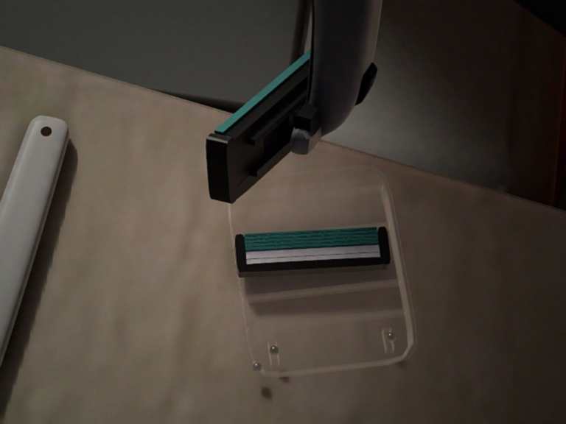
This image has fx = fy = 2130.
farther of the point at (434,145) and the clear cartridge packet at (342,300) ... The point at (434,145).
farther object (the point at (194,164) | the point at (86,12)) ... The point at (86,12).
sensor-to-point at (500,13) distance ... 108.1 cm.
